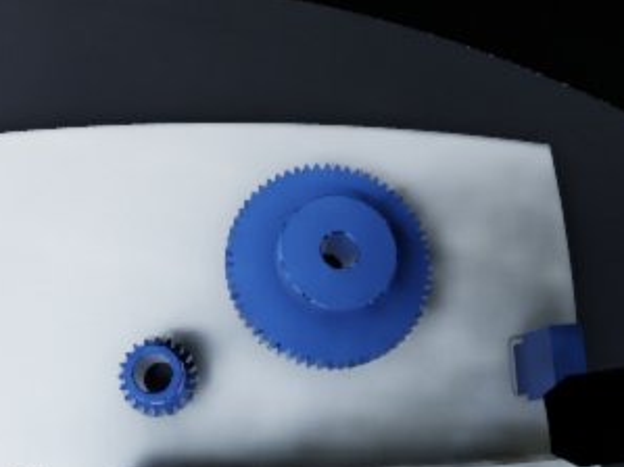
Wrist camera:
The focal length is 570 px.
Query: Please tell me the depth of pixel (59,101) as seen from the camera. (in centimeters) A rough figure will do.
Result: Around 19 cm
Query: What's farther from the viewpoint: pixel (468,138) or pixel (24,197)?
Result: Pixel (468,138)
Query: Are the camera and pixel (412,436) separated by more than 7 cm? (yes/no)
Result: Yes
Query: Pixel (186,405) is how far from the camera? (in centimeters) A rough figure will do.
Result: Around 16 cm
